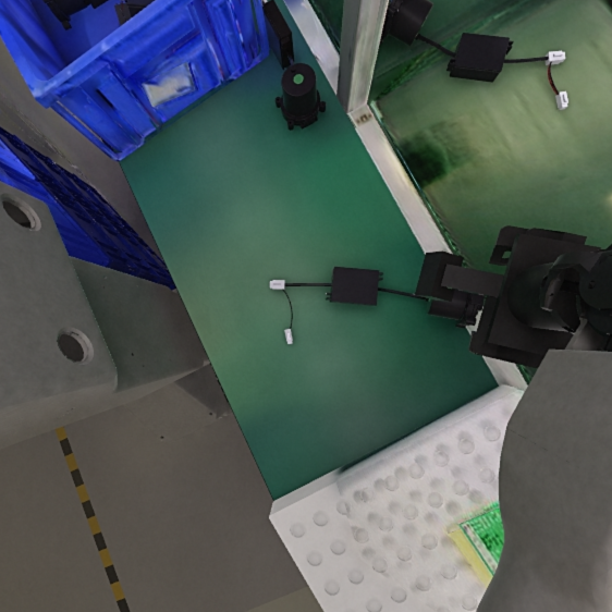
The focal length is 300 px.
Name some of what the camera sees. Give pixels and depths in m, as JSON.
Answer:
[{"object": "black cylindrical component", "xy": [303, 100], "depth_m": 0.505}]

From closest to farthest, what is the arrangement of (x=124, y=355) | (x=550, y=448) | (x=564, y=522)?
(x=564, y=522) → (x=550, y=448) → (x=124, y=355)

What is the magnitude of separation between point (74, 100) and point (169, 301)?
336 millimetres

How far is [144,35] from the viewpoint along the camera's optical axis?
0.415 meters

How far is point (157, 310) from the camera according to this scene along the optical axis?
1.636 feet

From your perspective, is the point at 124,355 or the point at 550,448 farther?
the point at 124,355

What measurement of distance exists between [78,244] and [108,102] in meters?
0.426

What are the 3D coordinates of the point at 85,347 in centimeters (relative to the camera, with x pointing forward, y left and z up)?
(22.7, 18.2, -3.7)

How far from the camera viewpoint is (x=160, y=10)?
1.327 ft

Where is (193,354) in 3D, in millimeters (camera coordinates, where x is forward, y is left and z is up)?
(553, 221, -99)

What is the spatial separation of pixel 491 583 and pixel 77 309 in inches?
13.61

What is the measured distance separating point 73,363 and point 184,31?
0.499 metres

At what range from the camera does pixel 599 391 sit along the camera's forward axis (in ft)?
0.533

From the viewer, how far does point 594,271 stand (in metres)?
0.194

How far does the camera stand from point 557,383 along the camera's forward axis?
19.0 centimetres

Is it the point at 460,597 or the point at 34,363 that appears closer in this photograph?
the point at 34,363

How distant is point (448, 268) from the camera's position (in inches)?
11.31

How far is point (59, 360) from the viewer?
193mm
